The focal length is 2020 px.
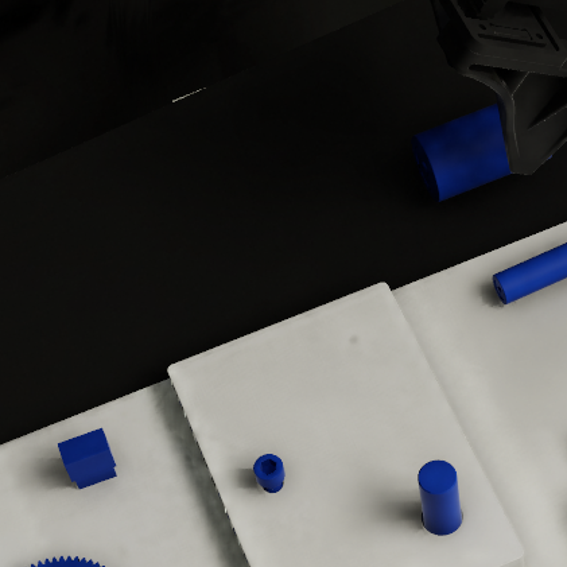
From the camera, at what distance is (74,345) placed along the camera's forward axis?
36.64 inches

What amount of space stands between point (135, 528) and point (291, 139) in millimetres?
220

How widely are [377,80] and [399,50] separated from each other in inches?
0.82

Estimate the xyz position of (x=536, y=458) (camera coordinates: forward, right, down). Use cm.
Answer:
(86.1, 10.8, 7.5)

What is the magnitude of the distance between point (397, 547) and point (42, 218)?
0.847 feet

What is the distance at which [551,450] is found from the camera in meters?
0.862

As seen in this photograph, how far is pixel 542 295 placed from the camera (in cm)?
90.6

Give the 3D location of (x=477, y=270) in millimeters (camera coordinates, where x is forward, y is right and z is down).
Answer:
(918, 88, -6)

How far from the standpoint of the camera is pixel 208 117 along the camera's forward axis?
0.995 m

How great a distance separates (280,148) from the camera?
979mm

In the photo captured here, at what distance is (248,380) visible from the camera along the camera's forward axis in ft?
2.902

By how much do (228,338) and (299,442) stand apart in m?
0.079

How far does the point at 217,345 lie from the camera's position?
92.1cm

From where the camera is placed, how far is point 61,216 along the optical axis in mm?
973
